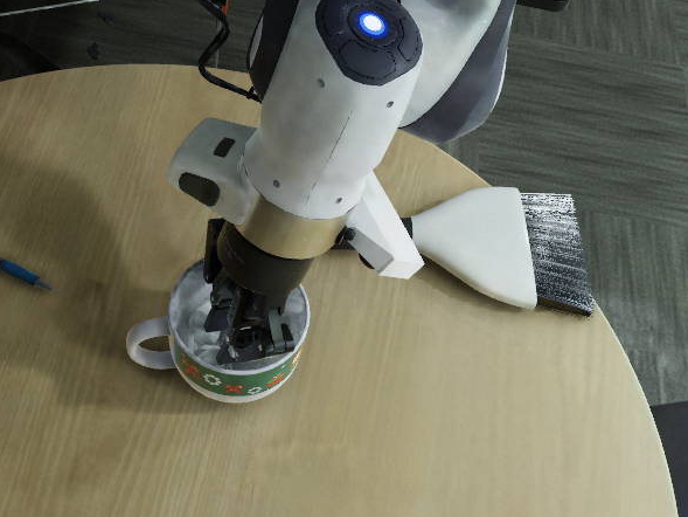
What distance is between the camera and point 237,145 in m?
0.649

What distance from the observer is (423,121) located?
0.652 meters

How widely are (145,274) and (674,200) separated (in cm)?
147.2

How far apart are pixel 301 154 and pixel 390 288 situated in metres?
0.356

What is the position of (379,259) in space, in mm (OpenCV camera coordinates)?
(26, 0, 681)

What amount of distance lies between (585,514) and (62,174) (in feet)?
1.951

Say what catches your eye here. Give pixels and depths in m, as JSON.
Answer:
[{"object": "chair", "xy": [37, 63], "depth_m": 1.116}]

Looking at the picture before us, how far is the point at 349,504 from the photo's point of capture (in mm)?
783

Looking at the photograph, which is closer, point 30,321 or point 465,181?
point 30,321

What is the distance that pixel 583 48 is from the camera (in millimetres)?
2224

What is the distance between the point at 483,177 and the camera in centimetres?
195.6

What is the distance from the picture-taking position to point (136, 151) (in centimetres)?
94.0

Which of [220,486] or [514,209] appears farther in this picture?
[514,209]

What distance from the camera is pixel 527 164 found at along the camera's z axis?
1997 mm

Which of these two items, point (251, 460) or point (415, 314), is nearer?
point (251, 460)

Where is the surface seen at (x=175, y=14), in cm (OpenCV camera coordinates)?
(-38.1, -55.2, 205.6)

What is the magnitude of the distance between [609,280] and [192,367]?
130.5 centimetres

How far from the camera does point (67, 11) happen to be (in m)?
2.006
